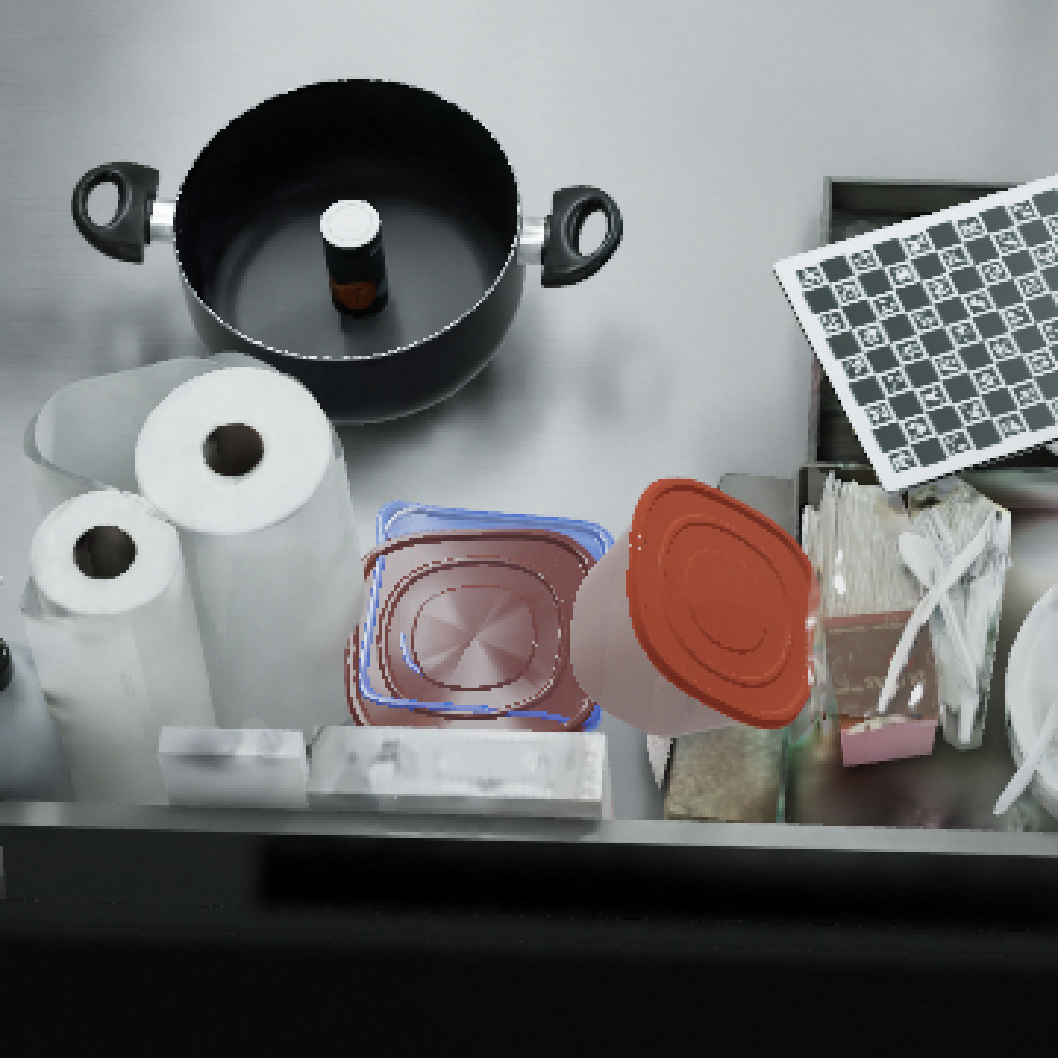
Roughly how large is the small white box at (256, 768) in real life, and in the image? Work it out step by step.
Actual span ≈ 9.3 cm
Edges: (162, 766), (308, 770)
Span in pixels = √((308 - 162)² + (770 - 766)²) = 146 px
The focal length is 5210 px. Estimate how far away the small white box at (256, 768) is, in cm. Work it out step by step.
Distance = focal length · actual span / span in pixels = 5210 · 9.3 / 146 = 331.9 cm
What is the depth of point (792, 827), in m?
3.347
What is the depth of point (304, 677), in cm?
342.6
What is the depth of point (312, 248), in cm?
374.0
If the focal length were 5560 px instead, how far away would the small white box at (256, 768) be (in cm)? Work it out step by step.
Distance = focal length · actual span / span in pixels = 5560 · 9.3 / 146 = 354.2 cm
